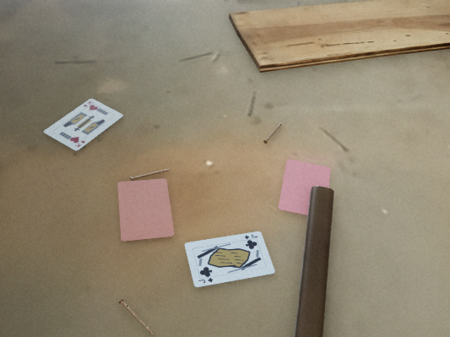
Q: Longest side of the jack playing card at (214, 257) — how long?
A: approximately 86 millimetres
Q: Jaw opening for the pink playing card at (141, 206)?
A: approximately 57 millimetres
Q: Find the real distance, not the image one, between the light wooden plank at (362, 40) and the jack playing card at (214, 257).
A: approximately 498 millimetres
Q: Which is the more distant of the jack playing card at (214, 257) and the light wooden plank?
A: the light wooden plank
